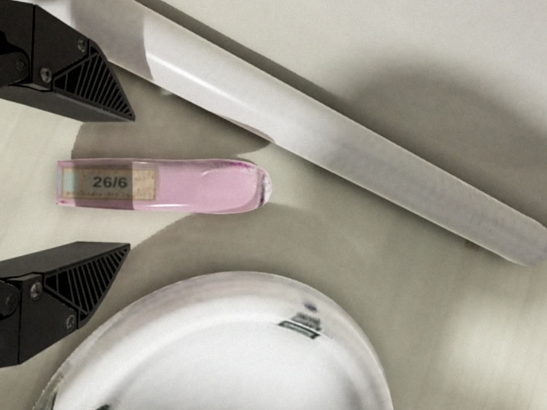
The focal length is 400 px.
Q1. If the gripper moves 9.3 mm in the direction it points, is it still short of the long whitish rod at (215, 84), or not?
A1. yes

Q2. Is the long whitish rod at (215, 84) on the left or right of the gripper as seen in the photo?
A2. right

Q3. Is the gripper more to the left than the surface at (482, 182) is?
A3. yes

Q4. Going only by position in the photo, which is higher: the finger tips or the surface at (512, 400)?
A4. the finger tips

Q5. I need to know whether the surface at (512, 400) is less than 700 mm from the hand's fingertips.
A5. yes

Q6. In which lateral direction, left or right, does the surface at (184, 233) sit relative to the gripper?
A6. right

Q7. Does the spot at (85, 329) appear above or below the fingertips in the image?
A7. below

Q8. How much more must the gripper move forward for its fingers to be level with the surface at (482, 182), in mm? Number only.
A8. 128

